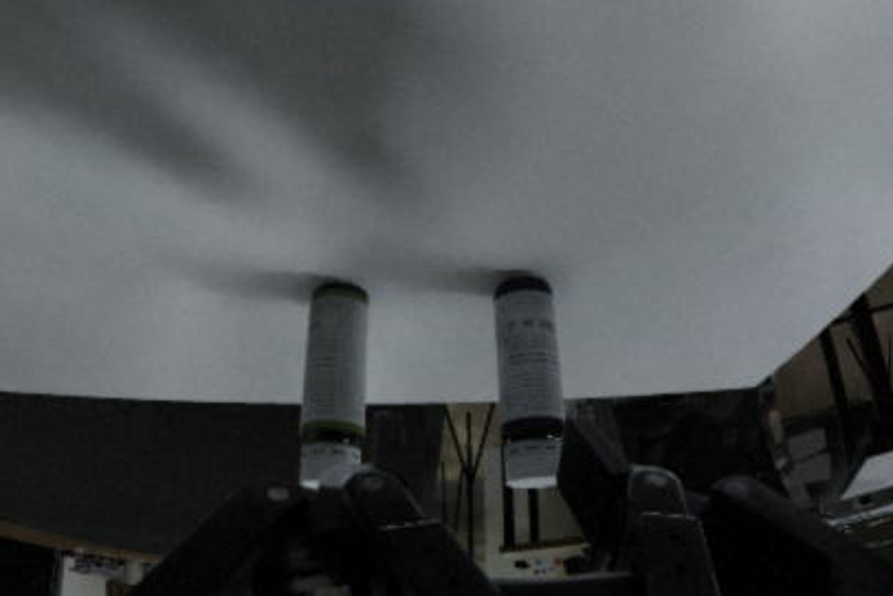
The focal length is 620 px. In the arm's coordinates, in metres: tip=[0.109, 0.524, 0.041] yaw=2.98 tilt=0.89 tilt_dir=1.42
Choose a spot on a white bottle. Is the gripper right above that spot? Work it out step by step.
White bottle: pixel (542, 412)
Where the gripper would land: (470, 220)
Error right in the image ≈ 0.028 m
Error up in the image ≈ -0.032 m
Image right, in the arm's axes = (cos(yaw), sin(yaw)) = (cos(2.98), sin(2.98)) = (-0.987, 0.161)
Image up, in the arm's axes = (-sin(yaw), cos(yaw)) = (-0.161, -0.987)
Move = error right × image right + error up × image up = 0.028 × (-0.987, 0.161) + (-0.032) × (-0.161, -0.987) = (-0.022, 0.036) m
Target = tip + move = (0.109, 0.524) + (-0.022, 0.036) = (0.087, 0.560) m
Distance to move = √((-0.022)² + 0.036²) = 0.042 m
Lined up (within 0.02 m)? 0.042 ≥ 0.02, so no
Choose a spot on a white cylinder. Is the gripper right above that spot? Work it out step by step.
White cylinder: pixel (326, 396)
Where the gripper would land: (470, 220)
Error right in the image ≈ -0.047 m
Error up in the image ≈ -0.042 m
Image right, in the arm's axes = (cos(yaw), sin(yaw)) = (cos(2.98), sin(2.98)) = (-0.987, 0.161)
Image up, in the arm's axes = (-sin(yaw), cos(yaw)) = (-0.161, -0.987)
Move = error right × image right + error up × image up = -0.047 × (-0.987, 0.161) + (-0.042) × (-0.161, -0.987) = (0.053, 0.034) m
Target = tip + move = (0.109, 0.524) + (0.053, 0.034) = (0.162, 0.558) m
Distance to move = √(0.053² + 0.034²) = 0.063 m
Lined up (within 0.02 m)? 0.063 ≥ 0.02, so no
